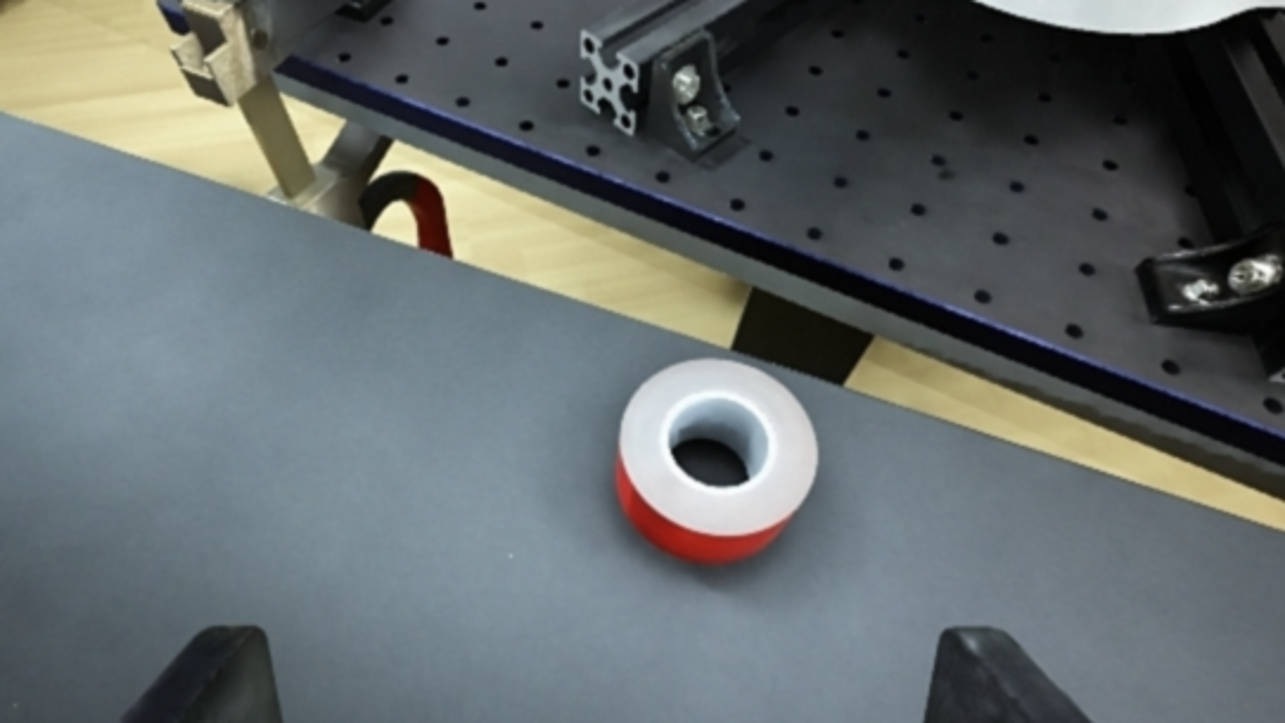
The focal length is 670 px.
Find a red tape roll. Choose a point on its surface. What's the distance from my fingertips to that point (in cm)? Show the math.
Where the fingertips would meet: at (602, 622), depth ≈ 9.9 cm
Red tape roll: at (643, 470), depth ≈ 17.0 cm
Forward = object depth − fingertip depth = 17.0 − 9.9 = 7.1 cm
Right of the fingertips ≈ 1.1 cm
Down from the fingertips ≈ -1.7 cm
Distance = √(forward² + right² + down²) = √(7.1² + 1.1² + (-1.7)²) = 7.4 cm
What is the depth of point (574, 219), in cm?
123.9
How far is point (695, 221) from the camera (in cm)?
24.8
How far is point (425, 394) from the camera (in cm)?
20.9
